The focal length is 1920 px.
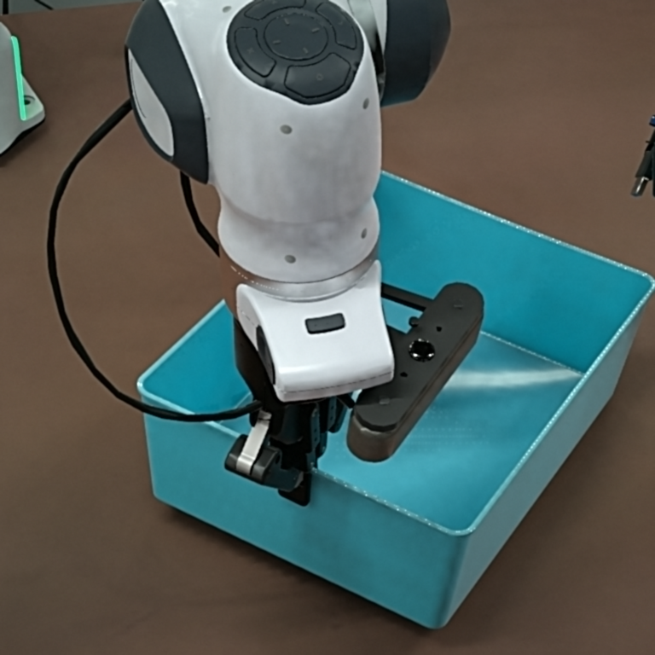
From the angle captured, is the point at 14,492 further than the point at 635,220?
No

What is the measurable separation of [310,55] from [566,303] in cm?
52.4

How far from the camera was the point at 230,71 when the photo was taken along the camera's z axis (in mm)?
947

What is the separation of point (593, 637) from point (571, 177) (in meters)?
0.523

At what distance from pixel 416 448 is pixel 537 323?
0.157 m

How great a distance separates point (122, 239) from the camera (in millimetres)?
1559

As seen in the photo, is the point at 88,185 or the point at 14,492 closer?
the point at 14,492

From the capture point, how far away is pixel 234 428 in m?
1.356

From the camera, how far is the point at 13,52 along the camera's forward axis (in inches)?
63.06

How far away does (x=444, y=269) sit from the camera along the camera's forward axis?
1462 mm

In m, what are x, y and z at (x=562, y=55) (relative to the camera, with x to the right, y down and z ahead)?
(0.222, -0.257, 1.814)

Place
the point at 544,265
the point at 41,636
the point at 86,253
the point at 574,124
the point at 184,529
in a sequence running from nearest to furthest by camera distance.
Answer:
the point at 41,636, the point at 184,529, the point at 544,265, the point at 86,253, the point at 574,124

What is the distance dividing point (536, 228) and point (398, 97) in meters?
0.541

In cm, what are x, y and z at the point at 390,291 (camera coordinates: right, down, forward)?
(3.6, -2.1, 108.9)

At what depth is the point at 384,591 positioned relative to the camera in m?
1.227

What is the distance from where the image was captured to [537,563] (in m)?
1.307

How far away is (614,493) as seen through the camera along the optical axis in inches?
53.68

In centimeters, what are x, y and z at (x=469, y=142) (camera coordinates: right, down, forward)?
(12.5, -16.4, 169.4)

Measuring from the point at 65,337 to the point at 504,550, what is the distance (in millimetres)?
381

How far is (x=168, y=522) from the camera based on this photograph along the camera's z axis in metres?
1.317

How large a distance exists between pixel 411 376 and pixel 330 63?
191 millimetres

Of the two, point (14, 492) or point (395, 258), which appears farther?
point (395, 258)

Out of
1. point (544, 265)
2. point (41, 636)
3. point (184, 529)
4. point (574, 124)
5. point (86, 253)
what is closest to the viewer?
point (41, 636)
